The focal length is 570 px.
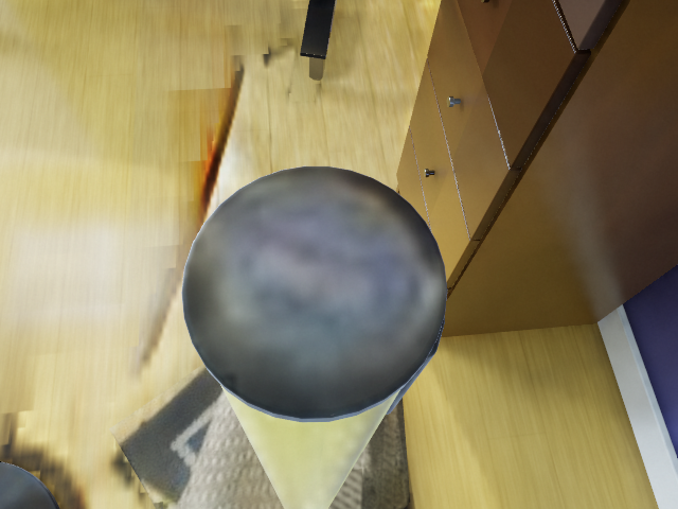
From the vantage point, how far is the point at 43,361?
114.1 centimetres

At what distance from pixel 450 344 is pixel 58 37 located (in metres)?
1.284

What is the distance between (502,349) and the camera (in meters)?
1.206

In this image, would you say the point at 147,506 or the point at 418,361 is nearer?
the point at 418,361

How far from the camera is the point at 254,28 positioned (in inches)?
62.12

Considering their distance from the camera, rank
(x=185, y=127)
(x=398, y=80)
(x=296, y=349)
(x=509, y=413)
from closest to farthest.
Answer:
(x=296, y=349) < (x=509, y=413) < (x=185, y=127) < (x=398, y=80)

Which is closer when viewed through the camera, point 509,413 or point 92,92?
point 509,413

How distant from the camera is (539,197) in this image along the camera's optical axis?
0.710m

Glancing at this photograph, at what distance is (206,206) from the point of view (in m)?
1.319

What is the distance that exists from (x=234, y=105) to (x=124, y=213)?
0.394 metres

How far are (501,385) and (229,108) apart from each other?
925 mm

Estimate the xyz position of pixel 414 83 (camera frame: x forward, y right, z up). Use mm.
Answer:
(1521, 201, 455)

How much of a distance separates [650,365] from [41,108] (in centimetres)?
148.9

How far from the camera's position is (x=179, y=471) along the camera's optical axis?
102.8 cm

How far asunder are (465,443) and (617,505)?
0.984 feet

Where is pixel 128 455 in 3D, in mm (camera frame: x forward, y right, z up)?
(1054, -388, -370)

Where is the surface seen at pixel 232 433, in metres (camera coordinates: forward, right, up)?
(1.059, -0.197, -0.331)

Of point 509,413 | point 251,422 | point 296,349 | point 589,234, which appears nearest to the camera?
point 296,349

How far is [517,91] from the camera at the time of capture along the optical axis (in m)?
0.617

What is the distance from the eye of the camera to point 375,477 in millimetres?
1044

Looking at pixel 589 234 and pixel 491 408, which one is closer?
pixel 589 234

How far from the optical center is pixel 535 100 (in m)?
0.579

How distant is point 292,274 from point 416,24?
162.6 centimetres
